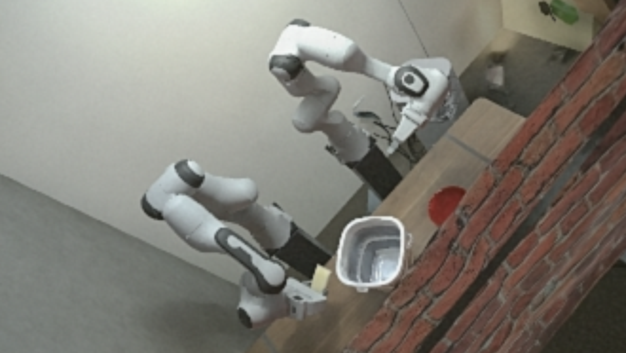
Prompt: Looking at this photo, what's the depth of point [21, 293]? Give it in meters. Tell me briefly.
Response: About 1.44m from the camera.

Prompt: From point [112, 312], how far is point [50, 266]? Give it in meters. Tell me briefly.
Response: About 0.25m, straight-line.

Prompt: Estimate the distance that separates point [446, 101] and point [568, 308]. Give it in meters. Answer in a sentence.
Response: It's about 1.32m.

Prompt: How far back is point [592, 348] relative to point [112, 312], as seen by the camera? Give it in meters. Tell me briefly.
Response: 0.29m farther.

